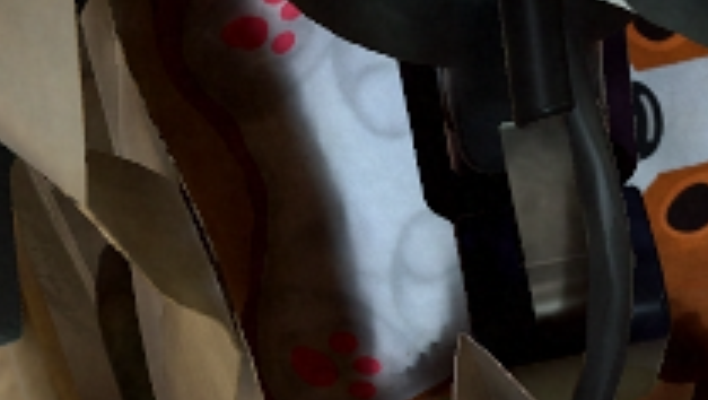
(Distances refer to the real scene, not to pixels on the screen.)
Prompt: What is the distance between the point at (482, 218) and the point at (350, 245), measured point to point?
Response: approx. 8.5 cm

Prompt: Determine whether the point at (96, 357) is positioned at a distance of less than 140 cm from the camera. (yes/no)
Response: yes

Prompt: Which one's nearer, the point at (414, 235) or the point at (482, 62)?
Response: the point at (482, 62)

